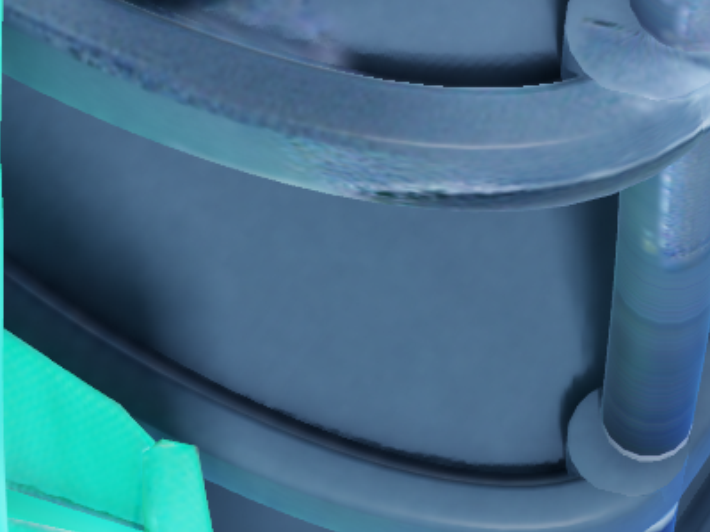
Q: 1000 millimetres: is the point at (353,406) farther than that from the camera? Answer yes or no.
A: No.
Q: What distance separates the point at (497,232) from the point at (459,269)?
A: 16 millimetres.
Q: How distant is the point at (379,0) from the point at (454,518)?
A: 229 millimetres.
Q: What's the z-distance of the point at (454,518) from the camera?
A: 768 millimetres.
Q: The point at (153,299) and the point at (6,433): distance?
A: 198 millimetres.
